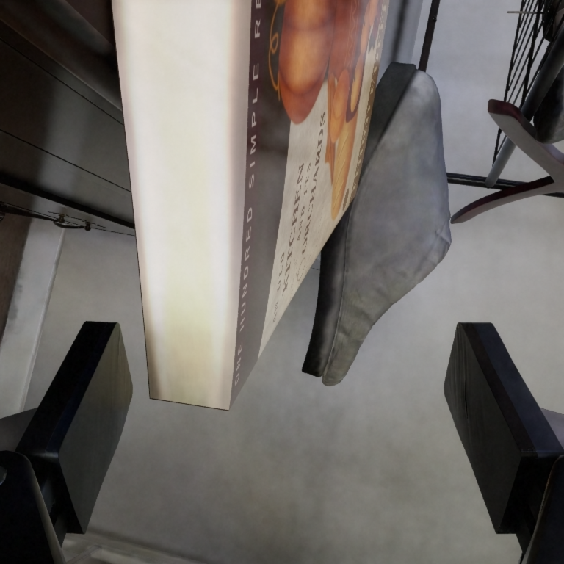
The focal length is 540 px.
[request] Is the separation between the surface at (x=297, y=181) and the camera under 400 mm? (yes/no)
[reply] yes
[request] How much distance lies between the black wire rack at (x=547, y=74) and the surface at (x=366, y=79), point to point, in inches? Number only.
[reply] 9.5
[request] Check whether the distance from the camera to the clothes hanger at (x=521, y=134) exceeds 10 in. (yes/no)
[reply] yes
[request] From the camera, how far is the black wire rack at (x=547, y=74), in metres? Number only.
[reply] 0.416
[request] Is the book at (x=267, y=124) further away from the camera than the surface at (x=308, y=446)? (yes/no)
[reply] no
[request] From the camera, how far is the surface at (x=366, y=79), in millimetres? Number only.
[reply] 253
